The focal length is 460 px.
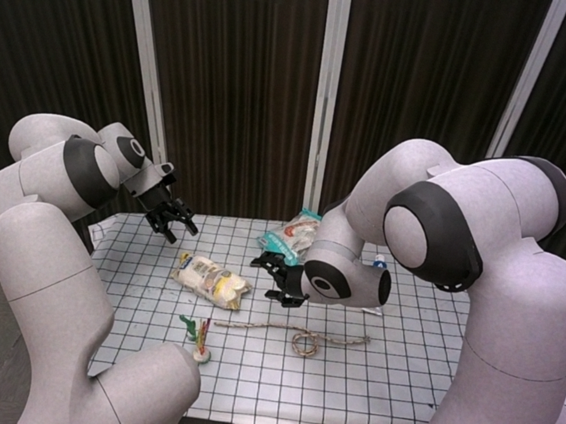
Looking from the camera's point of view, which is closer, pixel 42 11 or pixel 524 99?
pixel 42 11

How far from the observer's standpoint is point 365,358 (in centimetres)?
109.0

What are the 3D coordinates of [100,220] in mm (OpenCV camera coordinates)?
(-647, 29, 1594)

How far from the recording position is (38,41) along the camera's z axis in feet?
3.811

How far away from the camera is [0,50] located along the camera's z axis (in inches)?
43.70

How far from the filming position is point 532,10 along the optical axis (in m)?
1.275

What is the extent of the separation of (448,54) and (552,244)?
0.720m

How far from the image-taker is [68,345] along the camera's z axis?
1.783 ft

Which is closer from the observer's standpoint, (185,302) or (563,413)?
(563,413)

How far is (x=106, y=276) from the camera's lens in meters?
1.229

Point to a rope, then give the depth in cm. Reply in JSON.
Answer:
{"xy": [301, 352], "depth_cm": 108.3}

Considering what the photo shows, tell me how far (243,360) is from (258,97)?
766 millimetres

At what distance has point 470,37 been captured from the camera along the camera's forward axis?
50.75 inches

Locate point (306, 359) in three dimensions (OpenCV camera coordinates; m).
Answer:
(0.055, 0.346, 1.076)

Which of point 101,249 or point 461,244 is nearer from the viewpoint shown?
point 461,244

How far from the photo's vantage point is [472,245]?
454mm

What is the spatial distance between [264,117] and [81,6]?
0.588 m

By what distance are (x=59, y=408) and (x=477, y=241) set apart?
1.661 feet
